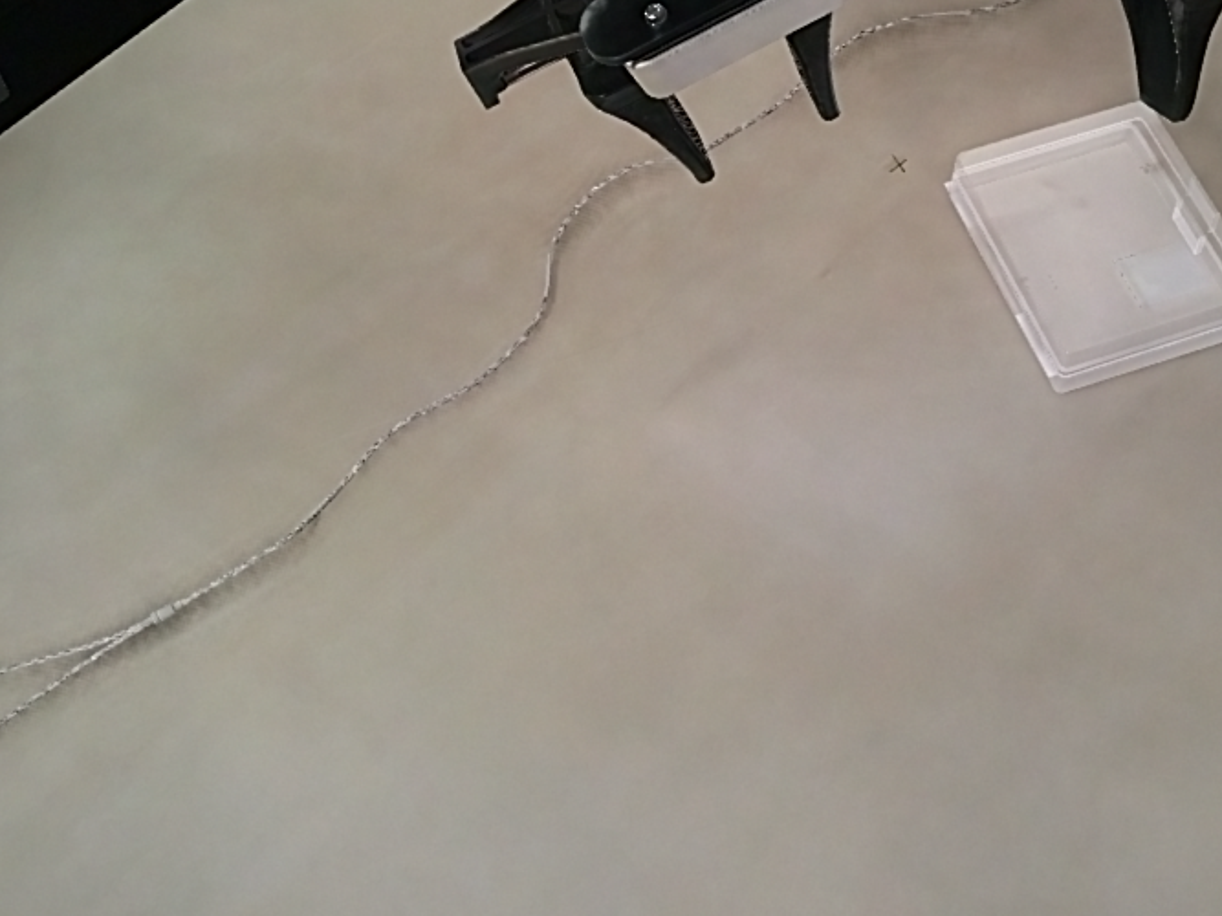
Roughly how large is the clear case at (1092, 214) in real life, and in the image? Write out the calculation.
Physical size ≈ 11.1 cm
Edges: (1046, 128), (1170, 358)
Size in the image = sqrt((1170 - 1046)^2 + (358 - 128)^2) = 261 px
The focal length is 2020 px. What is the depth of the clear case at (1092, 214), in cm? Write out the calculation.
Depth = focal length * physical size / size in the image = 2020 * 11.1 / 261 = 85.9 cm
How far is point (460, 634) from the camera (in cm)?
74.5
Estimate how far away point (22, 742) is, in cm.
72.1
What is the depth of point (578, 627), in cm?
74.7
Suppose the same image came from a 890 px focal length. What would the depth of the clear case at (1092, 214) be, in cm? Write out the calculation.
Depth = focal length * physical size / size in the image = 890 * 11.1 / 261 = 37.9 cm
